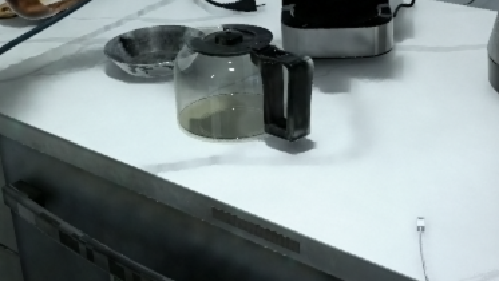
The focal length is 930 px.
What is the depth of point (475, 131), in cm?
97.5
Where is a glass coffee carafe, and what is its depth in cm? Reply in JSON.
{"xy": [233, 92], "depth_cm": 94.9}
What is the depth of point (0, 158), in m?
1.187
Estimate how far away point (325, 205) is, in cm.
85.7
